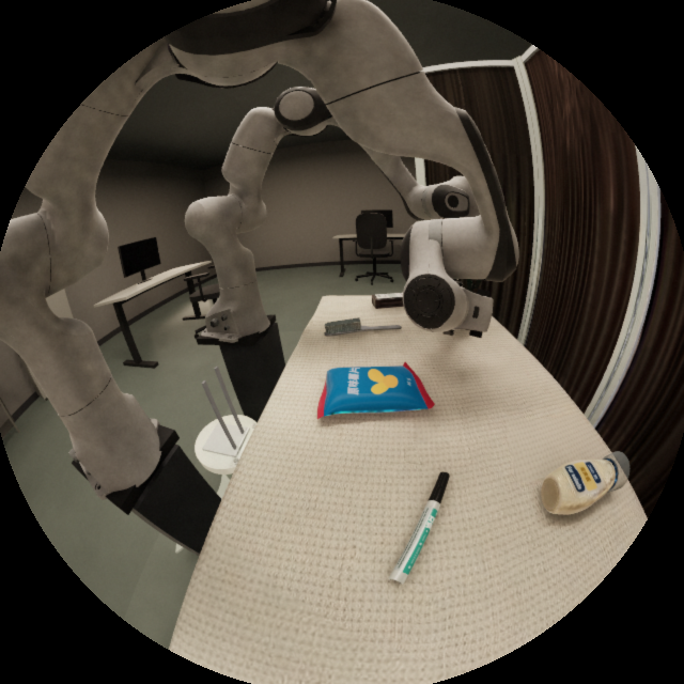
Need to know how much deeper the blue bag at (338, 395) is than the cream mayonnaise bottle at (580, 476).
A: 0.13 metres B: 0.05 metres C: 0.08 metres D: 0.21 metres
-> D
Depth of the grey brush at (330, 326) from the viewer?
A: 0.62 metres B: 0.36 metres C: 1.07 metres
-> A
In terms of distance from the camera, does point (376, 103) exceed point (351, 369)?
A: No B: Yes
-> A
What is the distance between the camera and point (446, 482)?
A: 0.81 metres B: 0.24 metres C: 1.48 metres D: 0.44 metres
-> B
